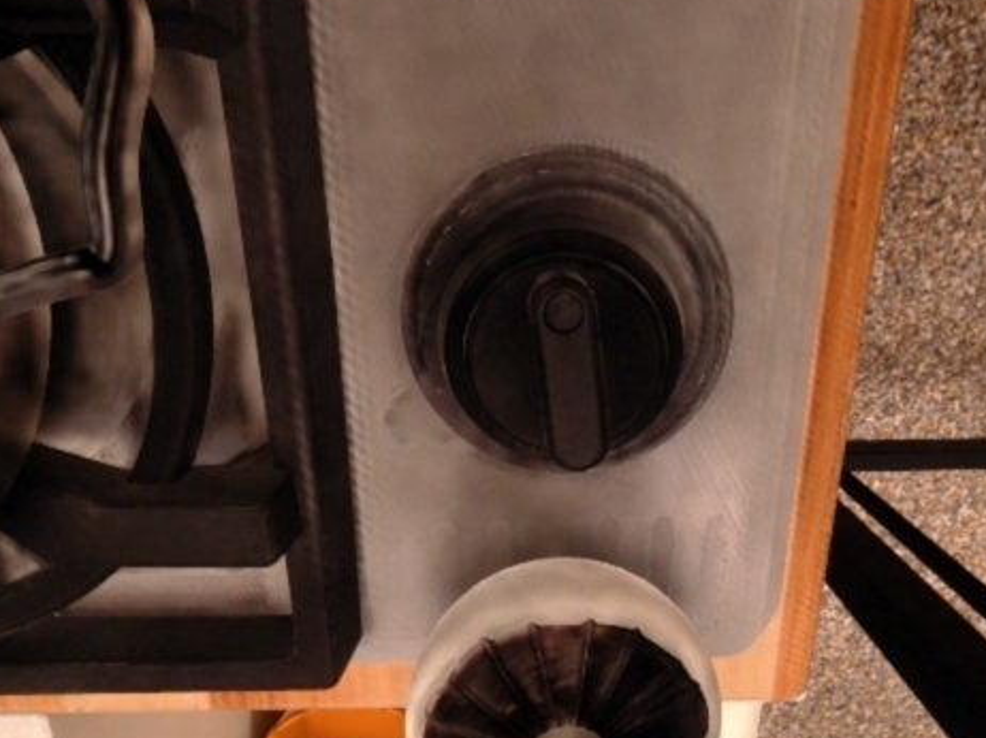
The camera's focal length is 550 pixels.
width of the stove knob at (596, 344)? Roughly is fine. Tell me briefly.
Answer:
The physical width of the stove knob at (596, 344) comes out to 3cm.
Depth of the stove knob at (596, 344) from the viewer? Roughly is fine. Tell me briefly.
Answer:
The distance from the camera to the stove knob at (596, 344) is 6cm.
